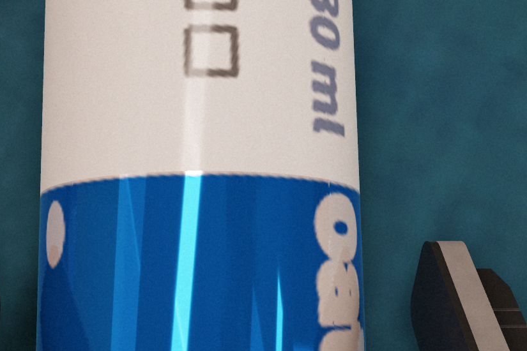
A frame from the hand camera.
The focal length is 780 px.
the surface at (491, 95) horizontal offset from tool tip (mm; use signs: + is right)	+74
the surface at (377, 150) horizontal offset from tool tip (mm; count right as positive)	+44
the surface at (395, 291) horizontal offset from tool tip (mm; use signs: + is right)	+47
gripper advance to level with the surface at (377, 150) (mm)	42
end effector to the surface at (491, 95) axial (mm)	53
